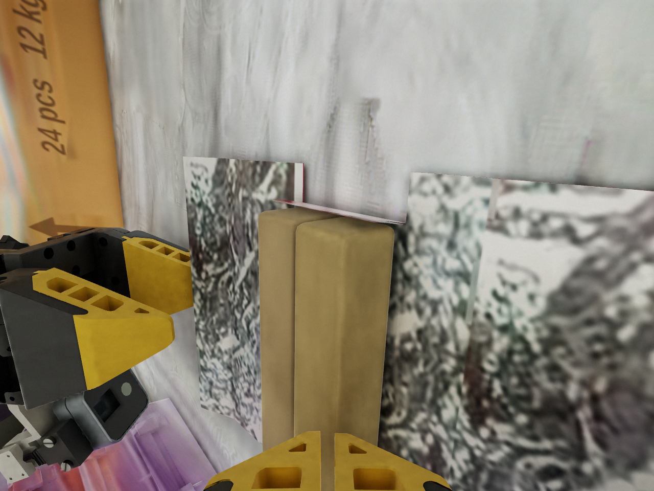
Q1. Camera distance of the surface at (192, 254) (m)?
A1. 0.204 m.

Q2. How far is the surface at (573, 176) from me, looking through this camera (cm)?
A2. 8.5 cm.

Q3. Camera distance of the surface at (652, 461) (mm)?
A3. 79 mm.

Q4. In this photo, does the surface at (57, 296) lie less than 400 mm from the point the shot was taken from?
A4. Yes.

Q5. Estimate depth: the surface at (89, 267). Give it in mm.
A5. 223 mm.

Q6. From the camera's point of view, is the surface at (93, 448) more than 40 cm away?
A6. No.

